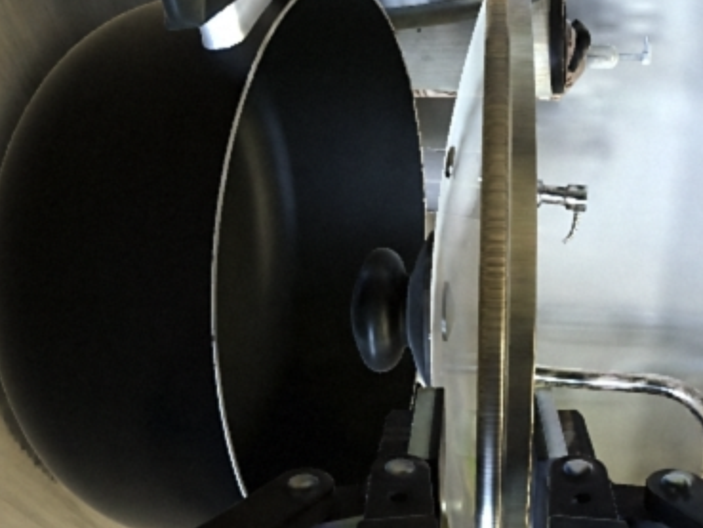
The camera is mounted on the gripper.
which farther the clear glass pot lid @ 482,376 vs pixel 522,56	pixel 522,56
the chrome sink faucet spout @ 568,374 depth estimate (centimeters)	91
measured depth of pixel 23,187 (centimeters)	22
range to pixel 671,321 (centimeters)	99
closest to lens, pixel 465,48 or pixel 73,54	pixel 73,54
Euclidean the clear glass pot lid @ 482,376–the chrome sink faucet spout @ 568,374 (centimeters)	82
